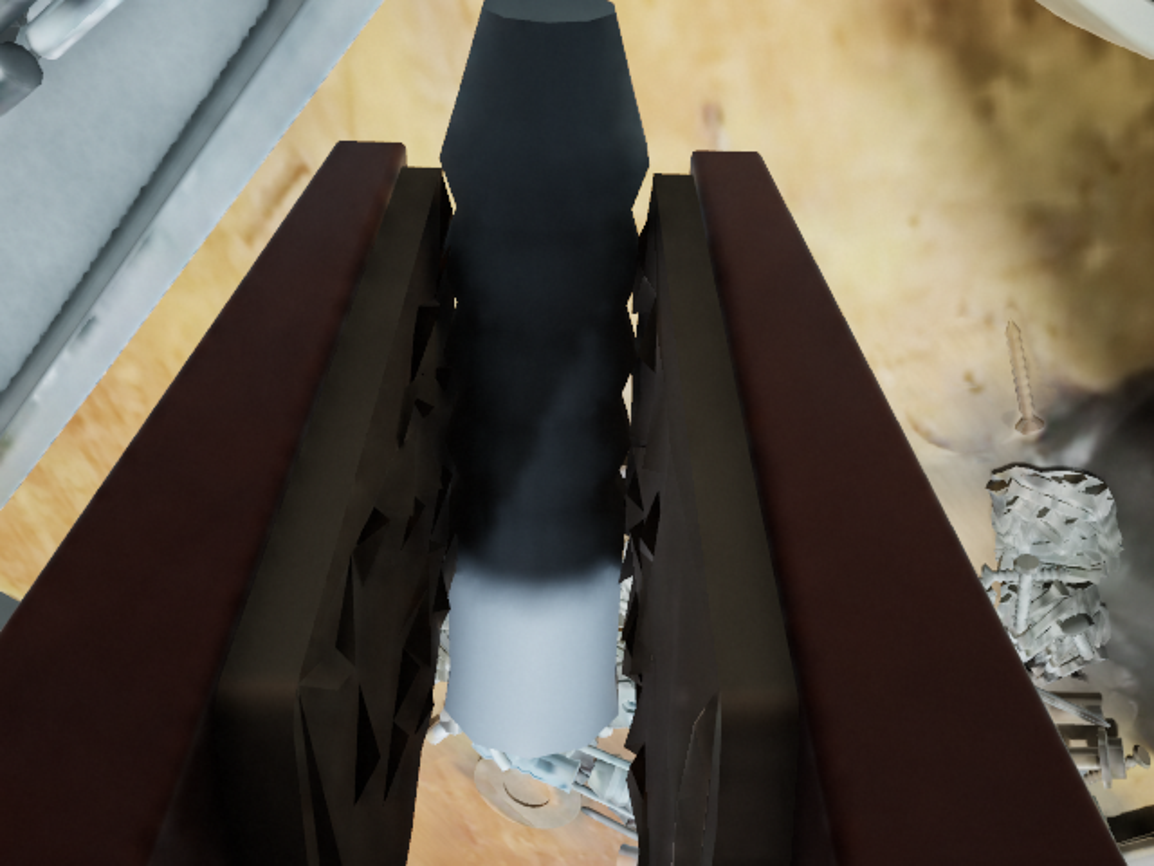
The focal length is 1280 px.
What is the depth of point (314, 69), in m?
0.23
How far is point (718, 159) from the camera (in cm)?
6.3
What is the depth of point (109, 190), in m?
0.31
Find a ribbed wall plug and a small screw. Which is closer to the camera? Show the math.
Ribbed wall plug: at (529, 574), depth ≈ 6.6 cm
Small screw: at (1028, 428), depth ≈ 27.5 cm
Depths: 6.6 < 27.5
Answer: ribbed wall plug
